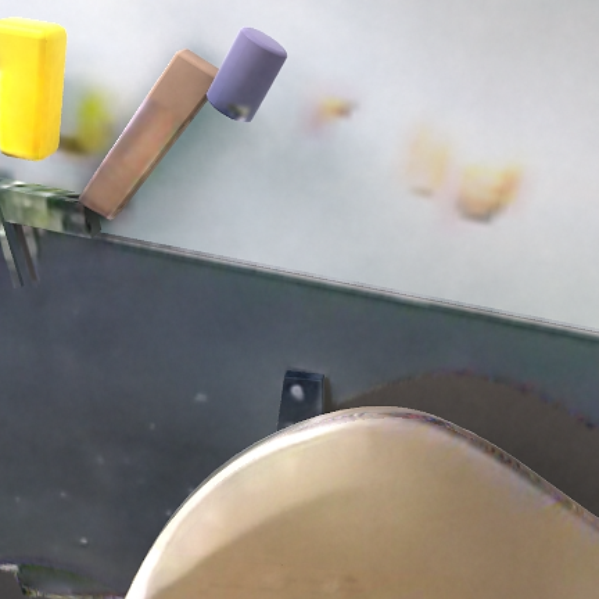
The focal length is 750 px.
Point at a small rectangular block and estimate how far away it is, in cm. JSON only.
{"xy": [182, 78], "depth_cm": 34.8}
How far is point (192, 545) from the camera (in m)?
0.34
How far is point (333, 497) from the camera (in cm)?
34.5
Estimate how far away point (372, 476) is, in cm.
34.7
